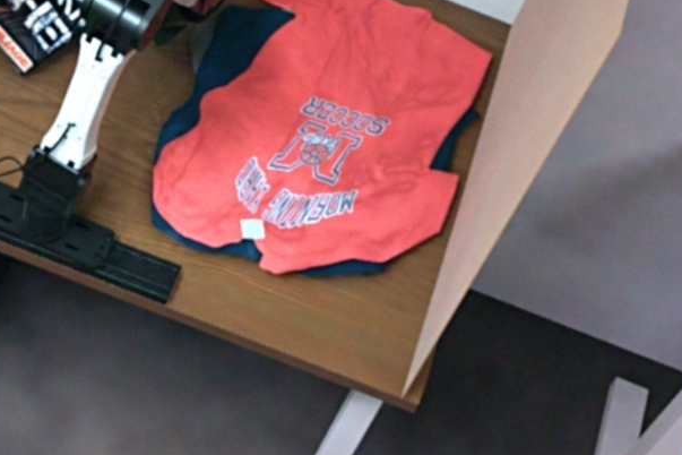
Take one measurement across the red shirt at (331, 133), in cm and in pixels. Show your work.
Actual size ≈ 40.3 cm
Edges: (218, 88), (456, 183)
Apparent size = sqrt((456 - 218)^2 + (183 - 88)^2) = 256 px
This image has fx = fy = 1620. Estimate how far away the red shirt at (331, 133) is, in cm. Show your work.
Depth = focal length * actual size / apparent size = 1620 * 40.3 / 256 = 255.0 cm
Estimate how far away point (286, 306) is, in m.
2.35
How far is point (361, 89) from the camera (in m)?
2.59
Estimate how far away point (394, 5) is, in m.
2.76
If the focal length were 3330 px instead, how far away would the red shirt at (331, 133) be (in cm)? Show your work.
Depth = focal length * actual size / apparent size = 3330 * 40.3 / 256 = 524.2 cm
